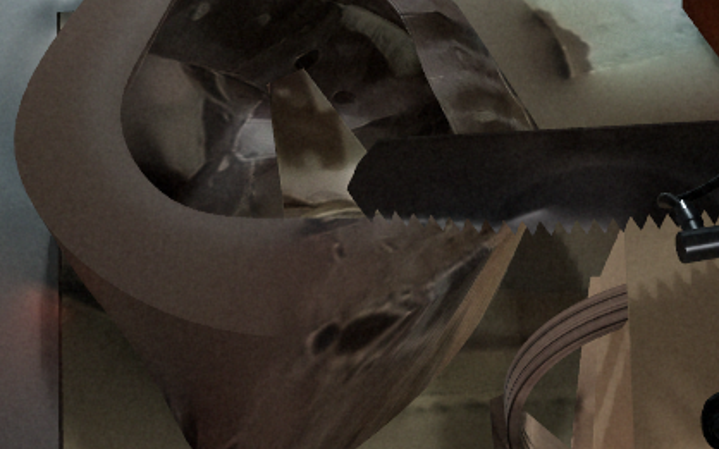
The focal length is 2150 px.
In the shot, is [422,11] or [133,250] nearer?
[133,250]

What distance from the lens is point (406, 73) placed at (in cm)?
106.9

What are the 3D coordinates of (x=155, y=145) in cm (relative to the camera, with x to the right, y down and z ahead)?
(-9.8, -3.8, 104.2)

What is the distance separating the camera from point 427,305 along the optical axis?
909mm

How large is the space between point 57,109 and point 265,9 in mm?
157

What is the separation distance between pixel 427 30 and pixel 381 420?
196 mm

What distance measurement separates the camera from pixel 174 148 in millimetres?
1041

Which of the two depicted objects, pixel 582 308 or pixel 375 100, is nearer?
pixel 582 308

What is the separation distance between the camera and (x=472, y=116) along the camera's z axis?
3.221 ft

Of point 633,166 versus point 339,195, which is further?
point 339,195

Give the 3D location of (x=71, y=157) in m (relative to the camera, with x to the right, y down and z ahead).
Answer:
(-0.128, -0.030, 0.961)

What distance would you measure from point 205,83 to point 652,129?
0.388 m

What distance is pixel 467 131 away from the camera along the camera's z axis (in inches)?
38.34

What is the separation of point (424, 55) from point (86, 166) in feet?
0.550

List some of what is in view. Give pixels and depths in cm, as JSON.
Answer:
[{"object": "pruning saw", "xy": [532, 171], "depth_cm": 75.3}]

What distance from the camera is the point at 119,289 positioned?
92.2 centimetres

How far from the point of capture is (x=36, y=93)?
3.275ft

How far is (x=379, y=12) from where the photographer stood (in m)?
1.076
